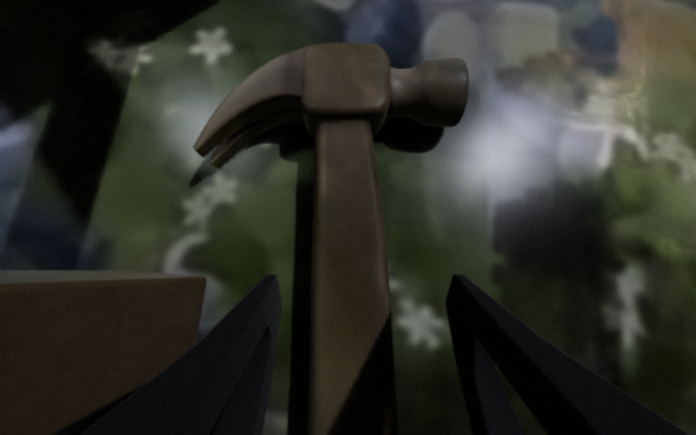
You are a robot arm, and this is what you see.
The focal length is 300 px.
In the depth comparison of the point at column 384, row 320 and the point at column 229, row 321, the closer one is the point at column 229, row 321.
The straight-line distance between the point at column 97, row 342 and the point at column 82, row 378 is 0.9 centimeters.
The point at column 451, row 125 has a depth from the camera of 13.8 centimeters.
The distance from the camera to the point at column 97, row 342 is 7.9 centimeters.
Measured from the camera, the point at column 82, row 378 is 7.5 centimeters away.
